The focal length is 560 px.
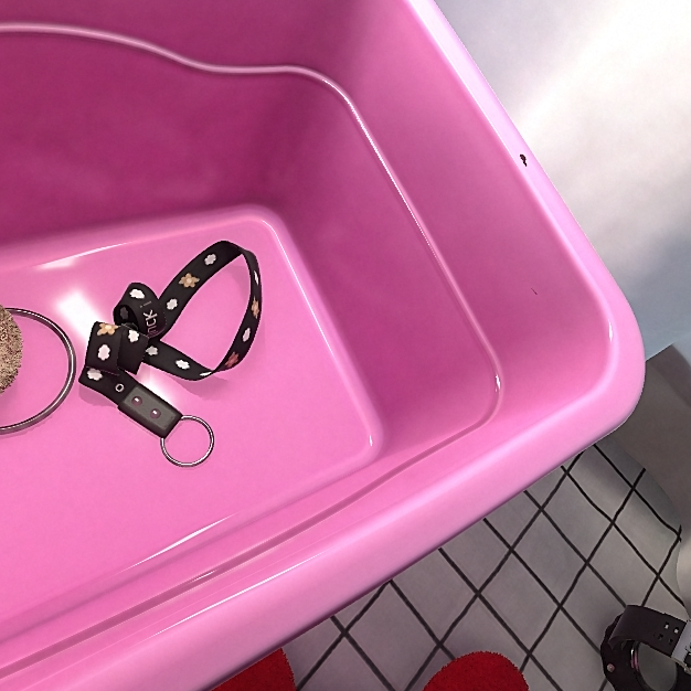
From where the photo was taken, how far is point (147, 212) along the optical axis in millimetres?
354

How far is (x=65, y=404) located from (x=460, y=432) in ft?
0.706

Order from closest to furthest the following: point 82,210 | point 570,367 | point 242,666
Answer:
point 242,666 → point 570,367 → point 82,210

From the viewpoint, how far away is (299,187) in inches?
14.57

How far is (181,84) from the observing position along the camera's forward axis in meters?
0.279

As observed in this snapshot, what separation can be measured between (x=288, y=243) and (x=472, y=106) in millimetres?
184

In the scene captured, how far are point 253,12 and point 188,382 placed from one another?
0.204m

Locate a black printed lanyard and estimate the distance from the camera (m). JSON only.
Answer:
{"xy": [157, 315], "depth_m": 0.324}

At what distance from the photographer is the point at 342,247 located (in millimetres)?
349

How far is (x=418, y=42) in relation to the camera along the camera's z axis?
0.260 metres

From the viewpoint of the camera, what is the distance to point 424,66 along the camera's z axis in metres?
0.262

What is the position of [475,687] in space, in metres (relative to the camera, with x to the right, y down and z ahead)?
(0.068, 0.178, 0.300)

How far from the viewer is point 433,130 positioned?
10.57 inches

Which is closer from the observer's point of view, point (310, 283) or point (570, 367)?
point (570, 367)

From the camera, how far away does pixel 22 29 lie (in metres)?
0.221

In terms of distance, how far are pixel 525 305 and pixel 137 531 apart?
22.9 cm

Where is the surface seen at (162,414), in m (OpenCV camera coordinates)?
(-0.105, 0.039, 0.322)

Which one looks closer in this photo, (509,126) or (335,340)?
(509,126)

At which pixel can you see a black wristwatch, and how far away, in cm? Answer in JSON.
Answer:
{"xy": [642, 638], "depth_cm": 33.8}
